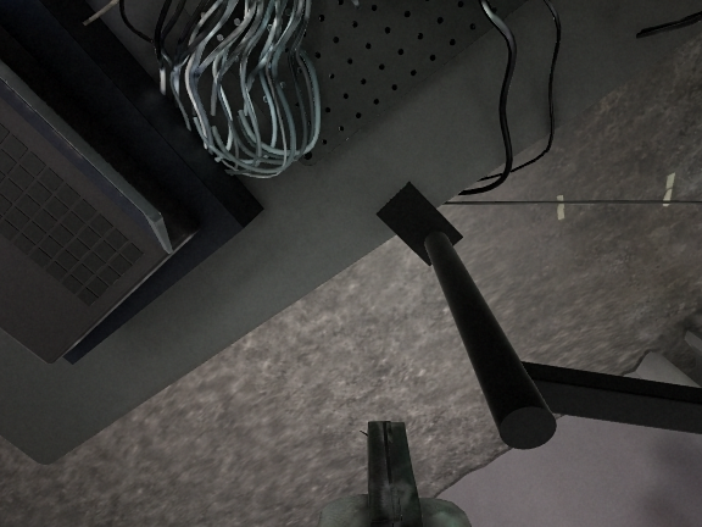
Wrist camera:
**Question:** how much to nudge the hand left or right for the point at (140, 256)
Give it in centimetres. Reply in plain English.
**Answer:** For the fingers to line up with the point at (140, 256), the hand should shift 22.8 cm to the left.

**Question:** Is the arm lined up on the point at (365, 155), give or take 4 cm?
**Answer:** No.

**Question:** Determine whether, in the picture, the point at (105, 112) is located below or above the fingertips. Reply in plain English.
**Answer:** In the picture, the point at (105, 112) is above the fingertips.

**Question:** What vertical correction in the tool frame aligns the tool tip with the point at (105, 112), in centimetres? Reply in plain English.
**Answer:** The vertical component of the point at (105, 112)'s offset from the gripper axis, in the wrist image, is 13.2 cm up.

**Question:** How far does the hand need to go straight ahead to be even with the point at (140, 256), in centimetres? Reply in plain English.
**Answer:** The point at (140, 256) lies ahead of the gripper tips, along the gripper axis, by 27.3 cm.

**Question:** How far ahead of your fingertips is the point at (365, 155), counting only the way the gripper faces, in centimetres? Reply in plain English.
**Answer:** The approach depth from the fingertips to the point at (365, 155) is about 39.6 cm.

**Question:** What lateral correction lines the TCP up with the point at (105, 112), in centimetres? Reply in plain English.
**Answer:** Relative to the jaws, the side-to-side position of the point at (105, 112) is 25.8 cm to the left.

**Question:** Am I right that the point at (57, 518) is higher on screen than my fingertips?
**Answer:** No.

